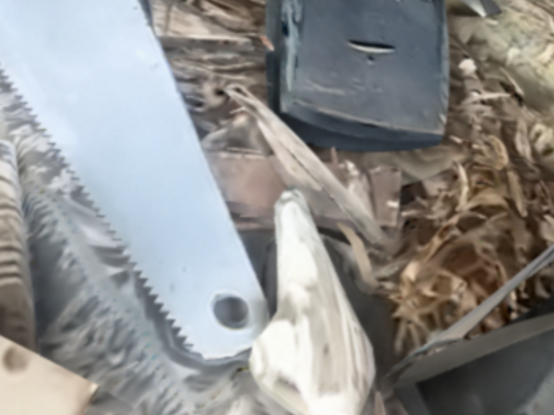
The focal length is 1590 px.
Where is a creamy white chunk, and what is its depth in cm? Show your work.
Location: (329, 340)
Opposite edges: (258, 337), (345, 297)
Span in pixels = sqrt((345 - 258)^2 + (337 - 297)^2) = 96 px
Physical span: about 3.1 cm
Depth = focal length * physical span / span in pixels = 1590 * 3.1 / 96 = 51.3 cm
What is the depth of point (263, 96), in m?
0.572
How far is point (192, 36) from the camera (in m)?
0.591
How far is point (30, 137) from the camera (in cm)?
57.3
